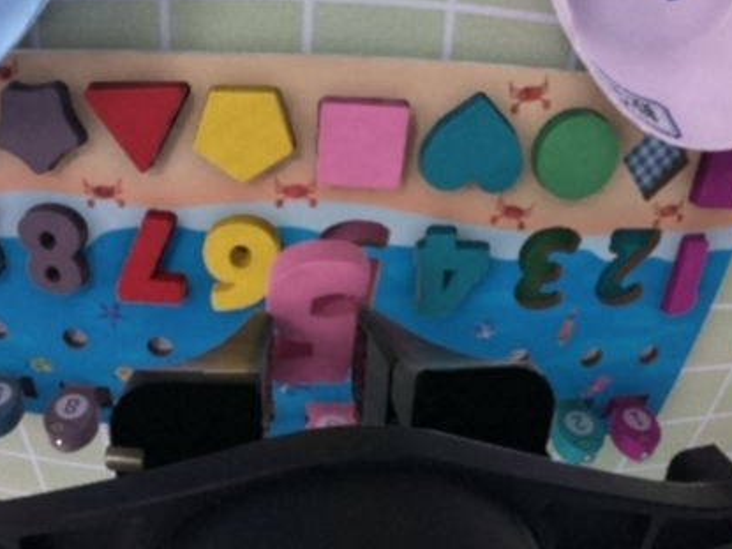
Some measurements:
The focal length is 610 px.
Distance, the pink bowl located at (731, 20) to point (524, 195)? Answer in millimeters. Digits only.

107

Estimate depth: the pink bowl located at (731, 20). Answer in millimeters. Digits only.

189

How long would a straight line from point (417, 122) to point (406, 90) be? Answer in millimeters. Digits only.

12

I need to know which of point (524, 195) and point (97, 113) is farther from the camera.

point (524, 195)

Taking 46 mm as the threshold, is point (374, 500) beyond it from the camera? Answer yes or no.

yes

What's the distance from my viewpoint to point (406, 90)? Answer in millimeters. Digits only.

193

